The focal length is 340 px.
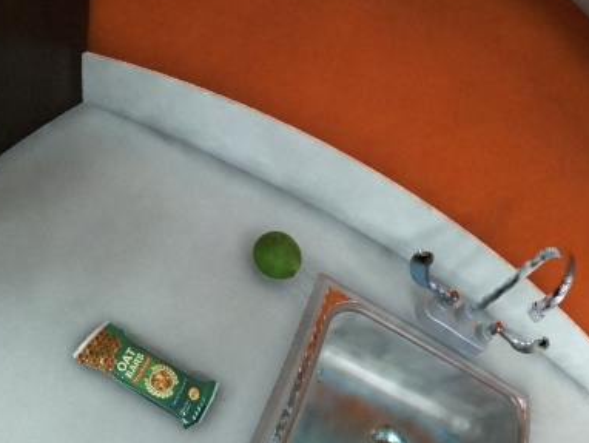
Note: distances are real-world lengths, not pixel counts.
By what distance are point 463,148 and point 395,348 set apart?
30.0 centimetres

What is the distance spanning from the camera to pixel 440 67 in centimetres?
38.1

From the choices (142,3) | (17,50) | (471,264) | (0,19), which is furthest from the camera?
(471,264)

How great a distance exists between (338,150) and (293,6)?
212mm

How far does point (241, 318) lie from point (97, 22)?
0.53 meters

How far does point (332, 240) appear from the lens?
1.700 ft

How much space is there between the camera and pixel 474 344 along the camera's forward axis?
1.512 ft

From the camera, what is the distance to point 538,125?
372 millimetres

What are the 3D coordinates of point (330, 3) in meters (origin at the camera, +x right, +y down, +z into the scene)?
(0.058, -0.271, 0.371)

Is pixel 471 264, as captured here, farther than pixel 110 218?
Yes

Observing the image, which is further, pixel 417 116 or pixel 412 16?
pixel 417 116

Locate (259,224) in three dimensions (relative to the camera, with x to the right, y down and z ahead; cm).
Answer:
(-4.9, 0.4, 48.1)

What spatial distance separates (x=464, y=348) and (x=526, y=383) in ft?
0.67

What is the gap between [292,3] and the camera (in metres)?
0.38

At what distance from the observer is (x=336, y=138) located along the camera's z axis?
48.7 centimetres

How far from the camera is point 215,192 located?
19.39 inches

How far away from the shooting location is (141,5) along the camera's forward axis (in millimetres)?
417
